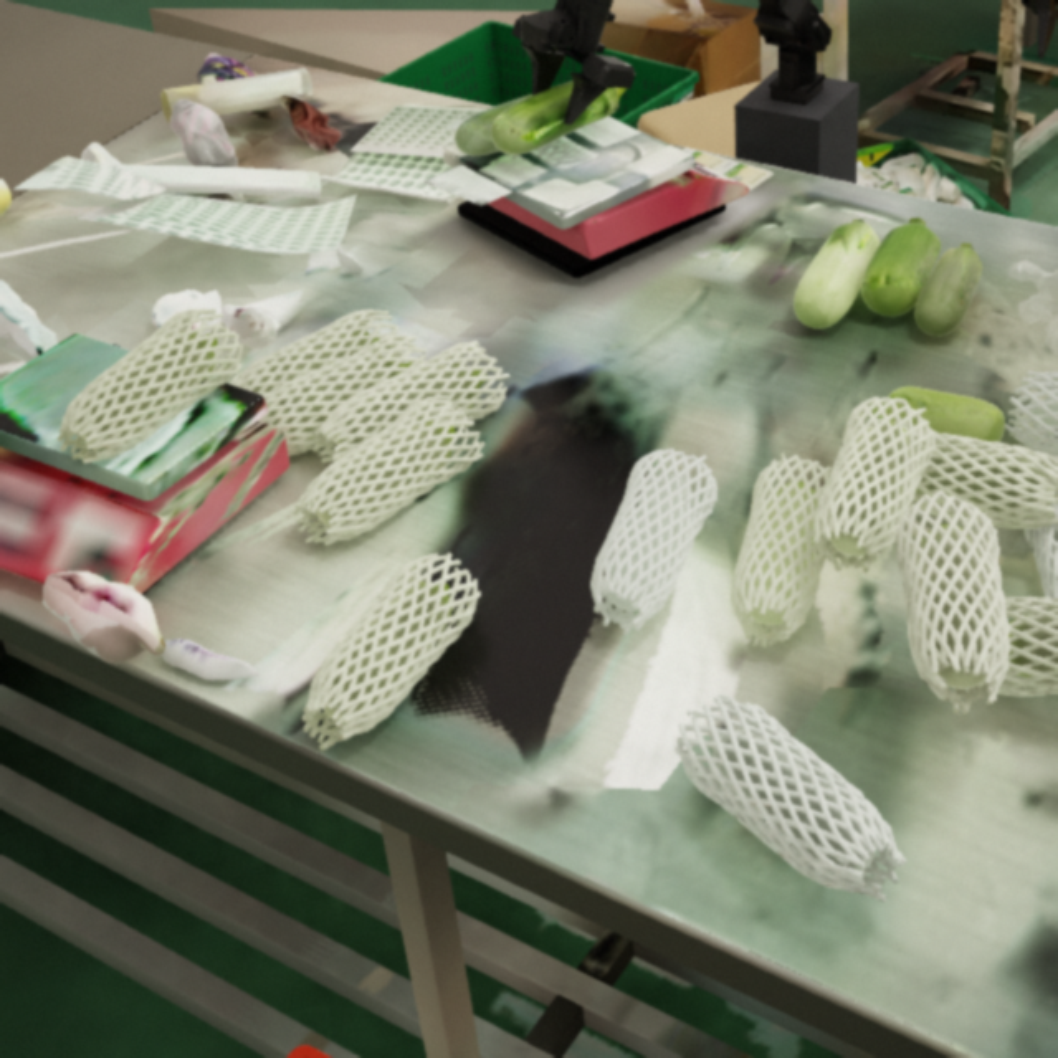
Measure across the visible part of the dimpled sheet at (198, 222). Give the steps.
Real span ~ 33.2 cm
Edge pixels: (102, 222), (348, 224)
Span in the image = sqrt((348 - 102)**2 + (224 - 222)**2) = 246 px
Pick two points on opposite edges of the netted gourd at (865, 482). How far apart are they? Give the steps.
Real span ~ 8.2 cm
Edge pixels: (831, 471), (912, 499)
Span in the image = sqrt((912 - 831)**2 + (499 - 471)**2) = 86 px
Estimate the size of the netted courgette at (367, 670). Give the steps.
Real span ~ 22.0 cm
Edge pixels: (310, 735), (457, 570)
Span in the image = sqrt((457 - 310)**2 + (735 - 570)**2) = 221 px
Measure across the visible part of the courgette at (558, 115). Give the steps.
Real span ~ 6.3 cm
Edge pixels: (547, 89), (567, 133)
Span in the image = sqrt((567 - 547)**2 + (133 - 89)**2) = 48 px
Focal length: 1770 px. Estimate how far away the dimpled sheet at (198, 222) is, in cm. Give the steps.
Distance from the camera = focal length * real span / span in the image = 1770 * 33.2 / 246 = 238.9 cm
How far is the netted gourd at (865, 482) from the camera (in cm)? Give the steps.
Distance from the camera = focal length * real span / span in the image = 1770 * 8.2 / 86 = 168.8 cm
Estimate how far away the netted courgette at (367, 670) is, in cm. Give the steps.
Distance from the camera = focal length * real span / span in the image = 1770 * 22.0 / 221 = 176.2 cm
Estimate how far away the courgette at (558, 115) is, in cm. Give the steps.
Distance from the camera = focal length * real span / span in the image = 1770 * 6.3 / 48 = 232.3 cm
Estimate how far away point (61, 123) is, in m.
2.827
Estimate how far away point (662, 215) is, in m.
2.287
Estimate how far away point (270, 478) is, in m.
1.967
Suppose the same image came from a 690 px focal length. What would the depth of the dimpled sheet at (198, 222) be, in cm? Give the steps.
Distance from the camera = focal length * real span / span in the image = 690 * 33.2 / 246 = 93.1 cm
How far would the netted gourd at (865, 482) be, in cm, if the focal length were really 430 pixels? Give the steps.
Distance from the camera = focal length * real span / span in the image = 430 * 8.2 / 86 = 41.0 cm
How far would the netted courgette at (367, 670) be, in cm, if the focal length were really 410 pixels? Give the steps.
Distance from the camera = focal length * real span / span in the image = 410 * 22.0 / 221 = 40.8 cm
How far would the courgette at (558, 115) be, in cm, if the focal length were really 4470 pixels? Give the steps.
Distance from the camera = focal length * real span / span in the image = 4470 * 6.3 / 48 = 586.7 cm
